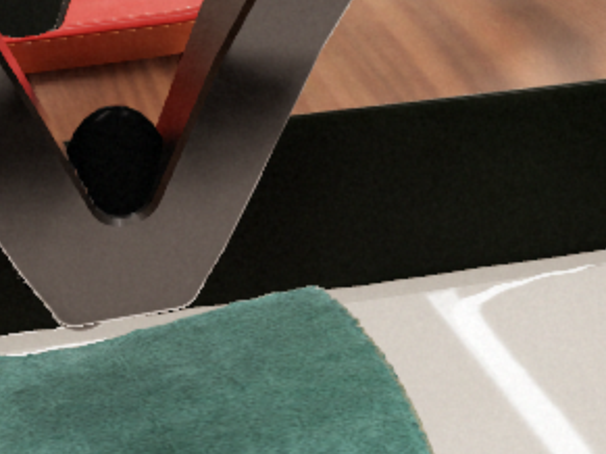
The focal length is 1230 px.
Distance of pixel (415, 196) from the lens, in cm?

24.9 cm

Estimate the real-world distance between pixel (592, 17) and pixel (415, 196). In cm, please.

17.8 cm

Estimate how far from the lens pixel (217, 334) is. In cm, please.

19.9 cm

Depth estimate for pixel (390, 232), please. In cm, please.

25.0 cm

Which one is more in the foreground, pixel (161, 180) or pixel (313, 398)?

Pixel (161, 180)

